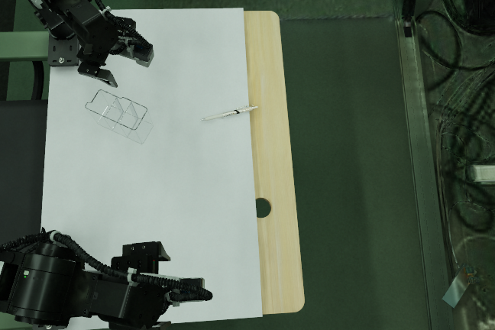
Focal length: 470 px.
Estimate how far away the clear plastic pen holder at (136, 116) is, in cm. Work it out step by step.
True size ~ 15.2 cm
Edges: (91, 101), (152, 129)
Apparent size = sqrt((152 - 91)**2 + (129 - 101)**2) = 67 px
Distance from the camera = focal length * true size / apparent size = 470 * 15.2 / 67 = 106.6 cm
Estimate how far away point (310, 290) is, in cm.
169.8
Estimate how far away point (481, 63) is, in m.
2.023
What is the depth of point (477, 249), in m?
1.788
